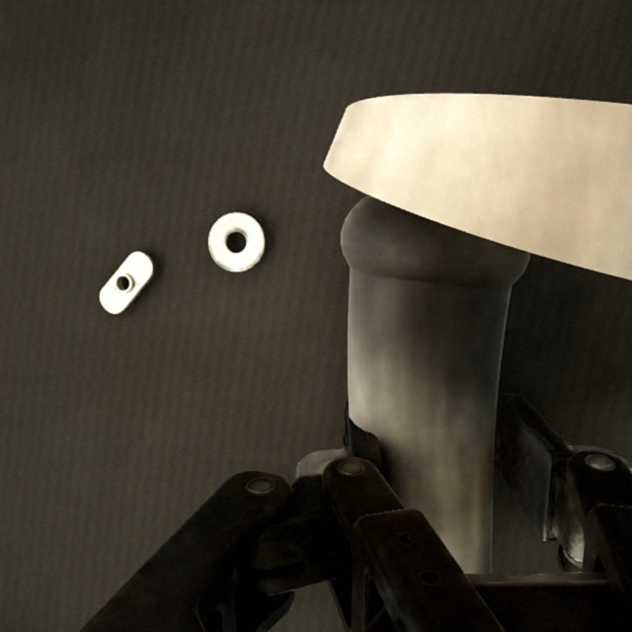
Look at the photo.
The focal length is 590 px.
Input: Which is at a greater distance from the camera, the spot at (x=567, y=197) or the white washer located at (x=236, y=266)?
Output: white washer located at (x=236, y=266)
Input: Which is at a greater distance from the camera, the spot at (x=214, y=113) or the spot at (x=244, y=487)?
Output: spot at (x=214, y=113)
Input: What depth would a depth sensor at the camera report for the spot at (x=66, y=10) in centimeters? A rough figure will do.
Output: 20
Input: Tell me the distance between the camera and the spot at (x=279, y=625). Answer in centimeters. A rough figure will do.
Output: 20
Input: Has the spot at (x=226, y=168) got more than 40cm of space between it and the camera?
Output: no
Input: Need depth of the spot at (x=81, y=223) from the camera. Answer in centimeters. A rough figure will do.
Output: 21
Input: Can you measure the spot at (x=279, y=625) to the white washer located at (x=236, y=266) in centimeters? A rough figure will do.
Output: 12
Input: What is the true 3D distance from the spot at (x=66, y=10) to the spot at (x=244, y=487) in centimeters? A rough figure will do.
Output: 17
